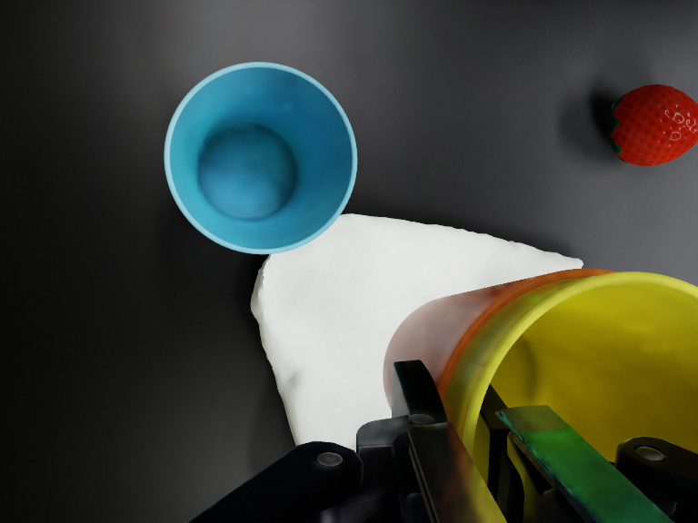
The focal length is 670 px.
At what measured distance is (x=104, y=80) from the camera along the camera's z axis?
343 mm

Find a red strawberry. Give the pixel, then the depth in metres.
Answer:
(636, 128), 0.372 metres

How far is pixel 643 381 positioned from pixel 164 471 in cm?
26.4

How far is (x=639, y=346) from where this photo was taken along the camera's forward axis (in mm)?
185

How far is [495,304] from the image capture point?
0.159m

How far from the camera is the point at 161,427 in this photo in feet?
1.184

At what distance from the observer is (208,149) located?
0.351 meters

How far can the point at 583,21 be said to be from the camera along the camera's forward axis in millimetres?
400

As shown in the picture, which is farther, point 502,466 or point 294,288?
point 294,288

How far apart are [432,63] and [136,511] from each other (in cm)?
29.5

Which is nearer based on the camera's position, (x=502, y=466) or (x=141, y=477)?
(x=502, y=466)

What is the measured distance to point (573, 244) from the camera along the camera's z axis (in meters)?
0.409

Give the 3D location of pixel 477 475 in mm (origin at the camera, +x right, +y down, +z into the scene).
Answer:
(19, 31, 99)

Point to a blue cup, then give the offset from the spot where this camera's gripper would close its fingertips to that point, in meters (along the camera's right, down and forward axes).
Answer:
[274,176], offset (-0.062, -0.081, 0.188)

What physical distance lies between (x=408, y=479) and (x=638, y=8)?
387mm

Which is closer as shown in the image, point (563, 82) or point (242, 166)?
point (242, 166)

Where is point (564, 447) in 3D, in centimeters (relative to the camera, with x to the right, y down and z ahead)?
(3.5, 3.0, 10.9)

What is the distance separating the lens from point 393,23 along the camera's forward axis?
374 mm

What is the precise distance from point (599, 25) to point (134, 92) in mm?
271
